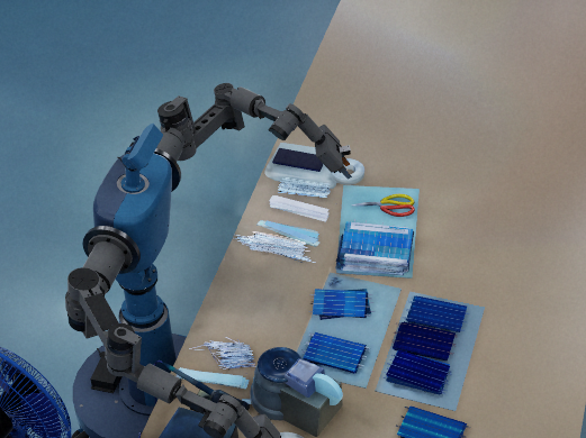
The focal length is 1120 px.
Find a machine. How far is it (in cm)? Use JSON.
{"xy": [295, 380], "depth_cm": 306.1}
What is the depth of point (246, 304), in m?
3.48
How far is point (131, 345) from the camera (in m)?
2.80
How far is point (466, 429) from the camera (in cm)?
314.6
